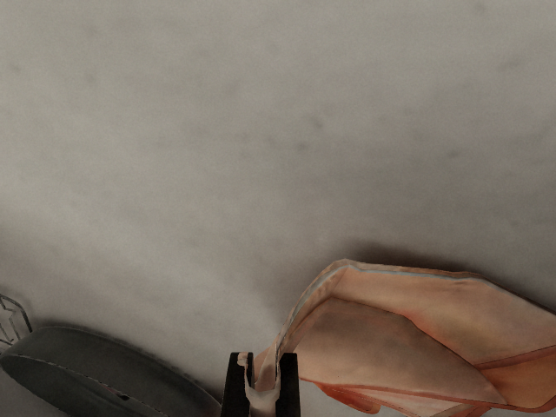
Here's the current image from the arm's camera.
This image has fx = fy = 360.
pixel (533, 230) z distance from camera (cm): 11
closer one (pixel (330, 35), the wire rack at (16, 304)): pixel (330, 35)
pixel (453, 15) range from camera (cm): 8
